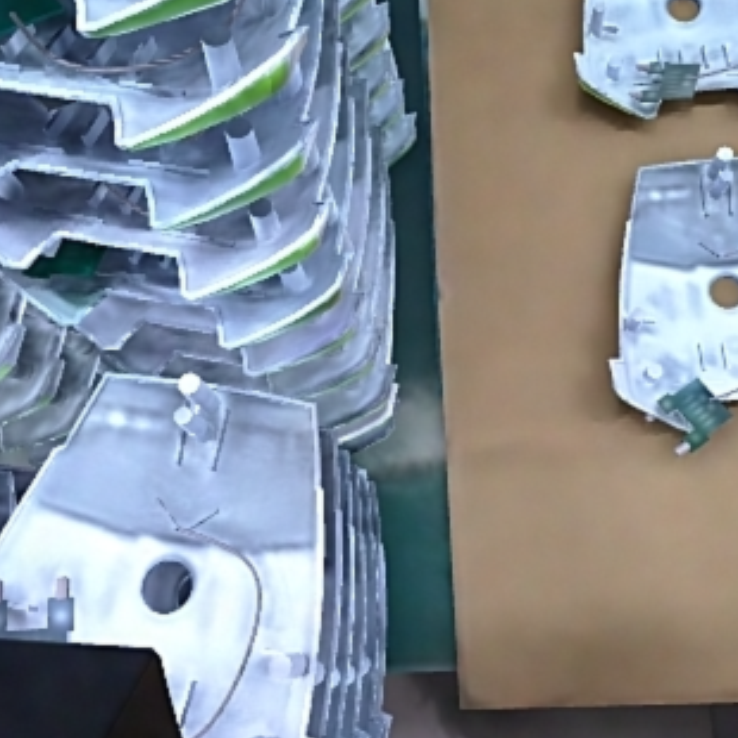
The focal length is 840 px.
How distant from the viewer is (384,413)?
0.997 feet

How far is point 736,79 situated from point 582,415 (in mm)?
156

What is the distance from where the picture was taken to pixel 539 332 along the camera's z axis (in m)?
0.343

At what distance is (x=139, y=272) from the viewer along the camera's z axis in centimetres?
24.4

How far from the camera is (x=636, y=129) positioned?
13.77 inches

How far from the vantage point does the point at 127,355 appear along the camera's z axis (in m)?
0.282

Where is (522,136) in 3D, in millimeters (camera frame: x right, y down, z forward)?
(69, -103, 358)

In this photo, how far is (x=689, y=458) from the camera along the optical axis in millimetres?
325

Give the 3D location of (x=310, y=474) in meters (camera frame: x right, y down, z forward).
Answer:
(-0.015, 0.028, 0.233)

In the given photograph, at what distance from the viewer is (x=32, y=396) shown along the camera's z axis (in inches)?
10.96

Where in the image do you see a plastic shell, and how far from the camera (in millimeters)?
[708, 239], 333 millimeters

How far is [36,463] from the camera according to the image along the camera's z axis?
33.4cm
